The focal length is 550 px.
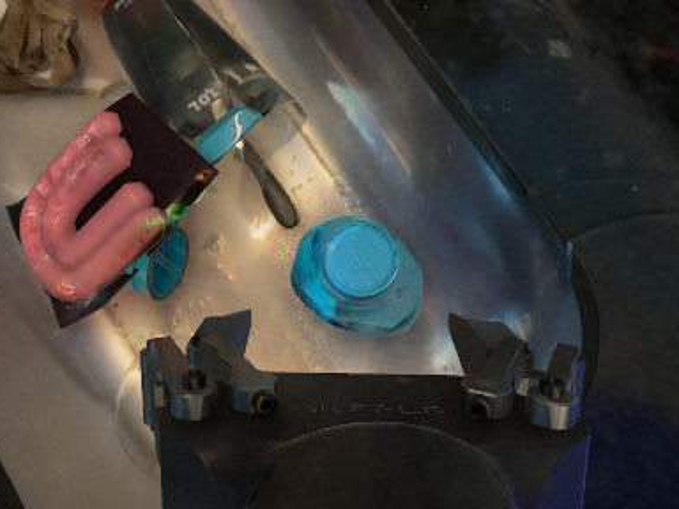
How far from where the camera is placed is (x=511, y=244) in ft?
1.239

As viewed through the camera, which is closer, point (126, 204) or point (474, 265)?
point (126, 204)

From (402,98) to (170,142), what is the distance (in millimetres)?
169

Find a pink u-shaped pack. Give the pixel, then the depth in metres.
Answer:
(78, 216), 0.415 metres

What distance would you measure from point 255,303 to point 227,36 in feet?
0.702

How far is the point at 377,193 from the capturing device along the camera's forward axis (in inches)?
18.20

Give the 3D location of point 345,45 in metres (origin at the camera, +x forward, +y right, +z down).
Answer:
(0.426, 0.004, -0.162)

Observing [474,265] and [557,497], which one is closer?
[557,497]

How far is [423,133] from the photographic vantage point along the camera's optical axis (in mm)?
398

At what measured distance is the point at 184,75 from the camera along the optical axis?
40.8cm

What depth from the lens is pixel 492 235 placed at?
0.394 meters

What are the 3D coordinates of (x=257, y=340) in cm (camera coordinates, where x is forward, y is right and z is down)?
(44.1, -6.7, 6.9)

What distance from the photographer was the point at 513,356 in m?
0.142

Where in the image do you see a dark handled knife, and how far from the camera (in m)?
(287, 220), 0.449 m

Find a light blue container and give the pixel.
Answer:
(333, 265)

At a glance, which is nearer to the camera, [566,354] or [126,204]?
[566,354]

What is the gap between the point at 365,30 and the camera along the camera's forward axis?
38.9 centimetres

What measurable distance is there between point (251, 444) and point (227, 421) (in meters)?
0.011

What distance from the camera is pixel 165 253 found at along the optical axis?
0.435 meters
